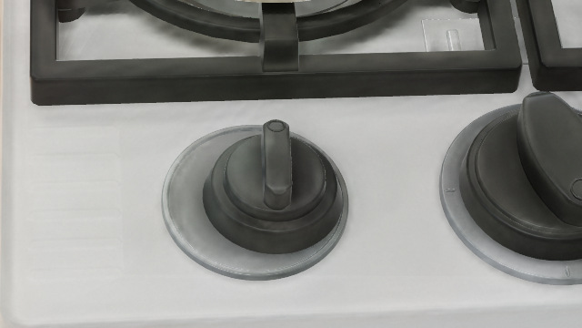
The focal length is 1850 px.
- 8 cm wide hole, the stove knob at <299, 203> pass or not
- Yes
